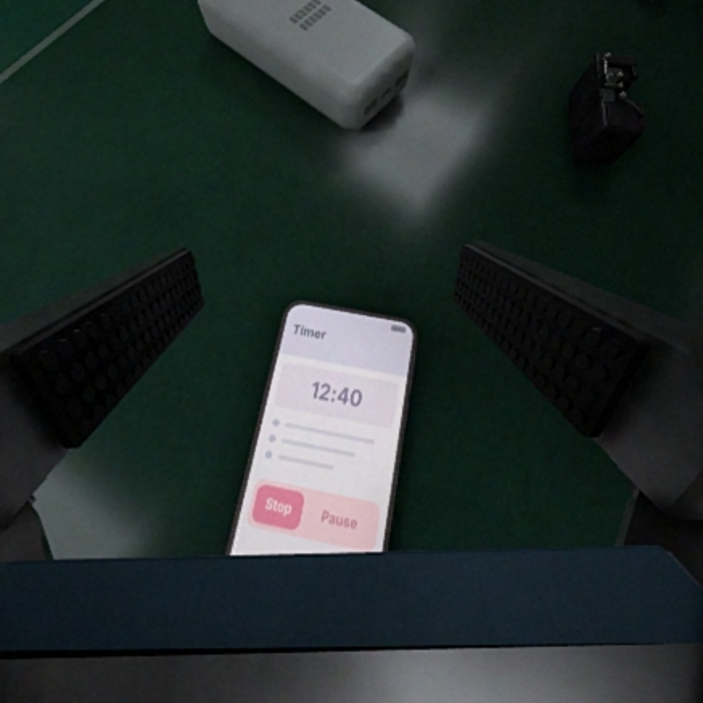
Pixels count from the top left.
Is distance camera to point 113,185 smaller than 40 centimetres?
1) No
2) Yes
2
what is distance between point 412,250 and point 113,185
1) 94.6 centimetres
2) 20.5 centimetres
3) 44.0 centimetres
2
Which is farther out, point 158,444 or point 650,23?
1) point 650,23
2) point 158,444
1
Say which is nearer to the lens: point 152,517 or point 599,652.
1) point 152,517
2) point 599,652
2
Estimate the distance between the camera and point 300,304.
1) 26.5 centimetres
2) 18.8 centimetres
2
